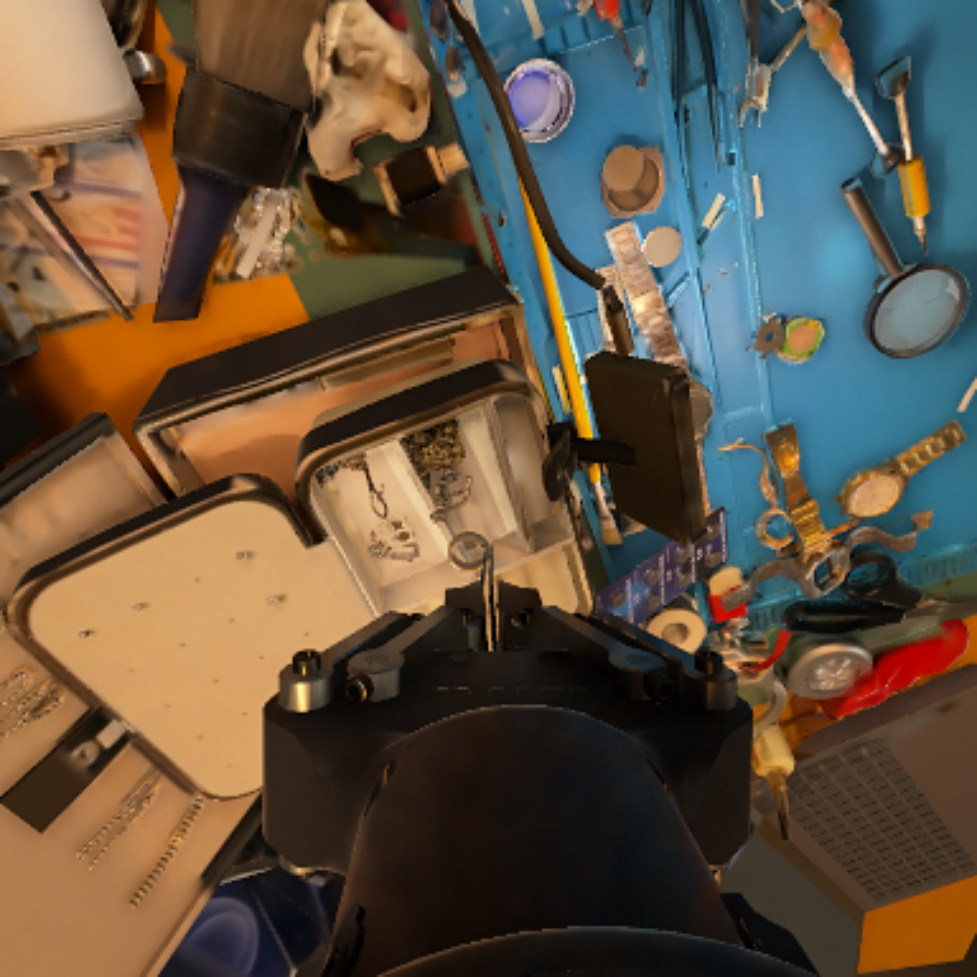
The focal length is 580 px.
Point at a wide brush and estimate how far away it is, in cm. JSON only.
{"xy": [237, 36], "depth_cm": 21.8}
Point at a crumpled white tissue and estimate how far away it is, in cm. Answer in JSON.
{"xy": [382, 75], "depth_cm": 23.7}
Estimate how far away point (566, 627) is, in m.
0.135
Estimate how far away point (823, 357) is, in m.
0.331
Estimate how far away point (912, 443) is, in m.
0.362
